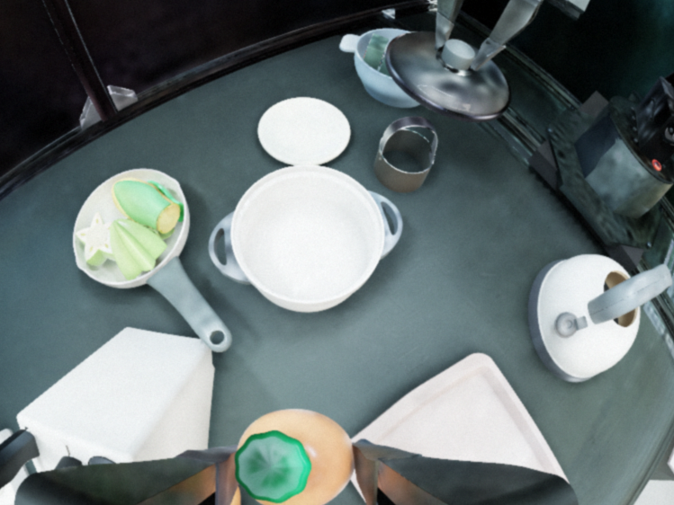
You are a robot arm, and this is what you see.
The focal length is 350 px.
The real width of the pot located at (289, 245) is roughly 4.5 inches.
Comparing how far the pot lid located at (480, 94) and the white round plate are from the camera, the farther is the white round plate.
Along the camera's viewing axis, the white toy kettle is 9.4 inches out.
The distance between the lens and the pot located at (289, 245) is 11.9 inches.
